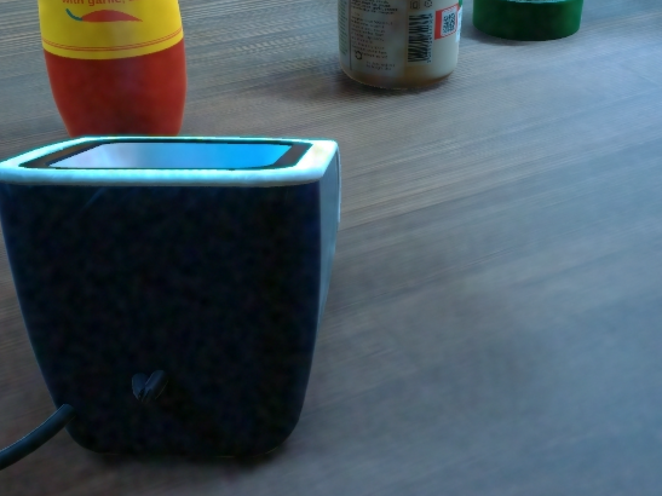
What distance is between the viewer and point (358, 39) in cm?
50.2

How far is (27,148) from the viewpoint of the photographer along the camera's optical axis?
459 mm

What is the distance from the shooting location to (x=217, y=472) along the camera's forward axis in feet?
0.902

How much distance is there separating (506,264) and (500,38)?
25.4 cm

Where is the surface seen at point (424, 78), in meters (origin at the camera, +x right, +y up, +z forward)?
(0.049, 0.090, 0.507)

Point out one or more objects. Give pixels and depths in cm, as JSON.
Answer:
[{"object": "white electronic gadget", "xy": [223, 278], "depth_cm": 24.7}]

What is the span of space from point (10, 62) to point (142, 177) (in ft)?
1.191

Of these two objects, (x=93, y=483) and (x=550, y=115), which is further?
(x=550, y=115)

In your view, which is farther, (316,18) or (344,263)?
(316,18)

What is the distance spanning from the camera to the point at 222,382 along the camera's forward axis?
263mm

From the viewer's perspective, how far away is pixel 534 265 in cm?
36.6

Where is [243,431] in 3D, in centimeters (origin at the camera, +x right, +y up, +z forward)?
(-2.5, -5.2, 27.0)

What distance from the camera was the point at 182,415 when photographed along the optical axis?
26.9 centimetres

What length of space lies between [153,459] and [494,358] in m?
0.115

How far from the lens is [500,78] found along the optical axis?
527mm

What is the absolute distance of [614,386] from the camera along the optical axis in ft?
1.000

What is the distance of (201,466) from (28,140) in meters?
0.247

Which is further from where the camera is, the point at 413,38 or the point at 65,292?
the point at 413,38
